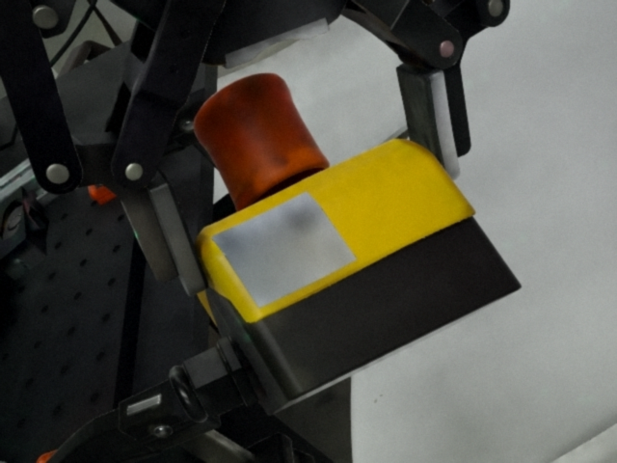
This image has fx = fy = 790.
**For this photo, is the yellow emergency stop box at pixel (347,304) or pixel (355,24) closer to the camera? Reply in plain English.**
In the comparison between the yellow emergency stop box at pixel (347,304) and pixel (355,24), the closer to the camera is the yellow emergency stop box at pixel (347,304).

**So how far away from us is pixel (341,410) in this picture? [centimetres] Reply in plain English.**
Pixel (341,410) lies at roughly 129.7cm from the camera.

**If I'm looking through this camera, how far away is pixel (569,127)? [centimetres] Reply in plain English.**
The z-distance from the camera to pixel (569,127) is 48.1cm.

